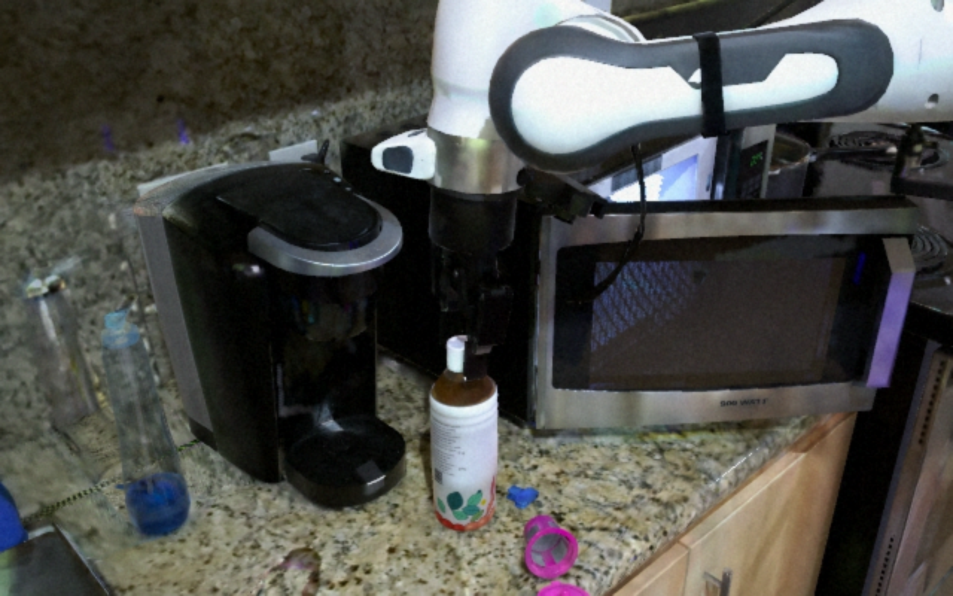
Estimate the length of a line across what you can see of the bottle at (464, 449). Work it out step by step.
True span: about 6.5 cm
Endpoints: (430, 449), (496, 449)
Span in pixels = 496 - 430 = 66 px
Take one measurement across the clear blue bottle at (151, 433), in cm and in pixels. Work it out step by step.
True span: about 4.7 cm
Endpoints: (119, 440), (169, 430)
Span in pixels = sqrt((169 - 119)^2 + (440 - 430)^2) = 51 px
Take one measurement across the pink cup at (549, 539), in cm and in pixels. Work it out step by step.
True span: about 5.9 cm
Endpoints: (548, 515), (552, 577)
Span in pixels = sqrt((552 - 548)^2 + (577 - 515)^2) = 62 px
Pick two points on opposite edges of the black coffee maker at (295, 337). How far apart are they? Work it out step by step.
True span: about 35.3 cm
Endpoints: (274, 165), (317, 503)
Span in pixels = sqrt((317 - 274)^2 + (503 - 165)^2) = 341 px
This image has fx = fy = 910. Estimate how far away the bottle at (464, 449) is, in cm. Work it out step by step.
Distance from the camera = focal length * true span / span in pixels = 910 * 6.5 / 66 = 89.6 cm
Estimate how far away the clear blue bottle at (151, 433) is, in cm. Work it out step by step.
Distance from the camera = focal length * true span / span in pixels = 910 * 4.7 / 51 = 83.9 cm
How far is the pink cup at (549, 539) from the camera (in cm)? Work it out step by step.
Distance from the camera = focal length * true span / span in pixels = 910 * 5.9 / 62 = 86.6 cm
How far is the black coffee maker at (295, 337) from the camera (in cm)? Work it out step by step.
Distance from the camera = focal length * true span / span in pixels = 910 * 35.3 / 341 = 94.2 cm
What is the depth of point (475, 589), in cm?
85.2
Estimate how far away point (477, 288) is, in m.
0.782
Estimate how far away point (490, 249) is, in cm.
77.0
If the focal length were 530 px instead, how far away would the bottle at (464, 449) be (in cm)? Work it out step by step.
Distance from the camera = focal length * true span / span in pixels = 530 * 6.5 / 66 = 52.2 cm
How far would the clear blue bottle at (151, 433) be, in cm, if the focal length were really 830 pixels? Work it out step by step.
Distance from the camera = focal length * true span / span in pixels = 830 * 4.7 / 51 = 76.5 cm
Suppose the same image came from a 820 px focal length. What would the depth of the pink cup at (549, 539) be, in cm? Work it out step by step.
Distance from the camera = focal length * true span / span in pixels = 820 * 5.9 / 62 = 78.0 cm
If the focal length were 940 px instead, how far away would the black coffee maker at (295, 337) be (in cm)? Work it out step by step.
Distance from the camera = focal length * true span / span in pixels = 940 * 35.3 / 341 = 97.3 cm
